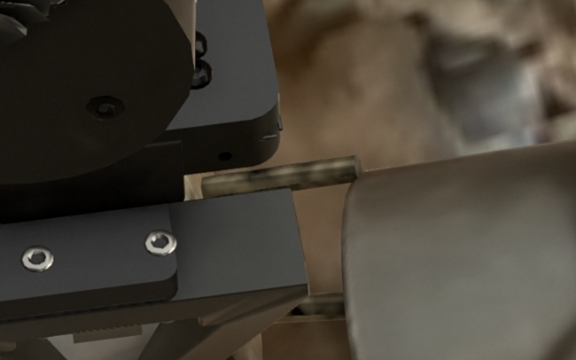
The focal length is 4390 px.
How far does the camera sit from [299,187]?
822 millimetres

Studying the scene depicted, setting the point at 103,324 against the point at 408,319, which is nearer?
the point at 103,324

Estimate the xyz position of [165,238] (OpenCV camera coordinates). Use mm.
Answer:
(-20, 10, 724)

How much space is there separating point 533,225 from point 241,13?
0.304 feet

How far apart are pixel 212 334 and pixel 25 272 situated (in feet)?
0.131

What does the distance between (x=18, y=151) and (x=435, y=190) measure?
0.185 metres

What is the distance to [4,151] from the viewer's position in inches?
24.97

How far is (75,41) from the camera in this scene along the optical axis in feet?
2.013

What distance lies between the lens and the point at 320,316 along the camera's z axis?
0.821m

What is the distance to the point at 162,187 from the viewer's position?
72.4 cm

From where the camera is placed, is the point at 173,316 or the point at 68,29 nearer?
the point at 68,29

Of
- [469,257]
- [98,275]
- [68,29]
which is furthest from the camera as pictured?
[469,257]

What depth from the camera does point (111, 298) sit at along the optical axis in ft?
2.366

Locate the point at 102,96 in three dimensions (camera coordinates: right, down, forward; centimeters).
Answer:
(-2.6, -1.2, 62.4)

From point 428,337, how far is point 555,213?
0.032m

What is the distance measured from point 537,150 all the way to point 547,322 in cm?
3.8

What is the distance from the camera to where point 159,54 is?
616 millimetres

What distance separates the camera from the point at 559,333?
2.591 feet

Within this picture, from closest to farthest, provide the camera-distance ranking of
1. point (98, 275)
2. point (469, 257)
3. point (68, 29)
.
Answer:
point (68, 29) < point (98, 275) < point (469, 257)

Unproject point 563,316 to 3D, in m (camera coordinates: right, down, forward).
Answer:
(0.049, 0.024, 0.789)

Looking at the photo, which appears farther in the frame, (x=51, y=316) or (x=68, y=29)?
(x=51, y=316)

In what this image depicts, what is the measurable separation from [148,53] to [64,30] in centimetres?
1.3

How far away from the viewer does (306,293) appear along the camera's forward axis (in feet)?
2.389
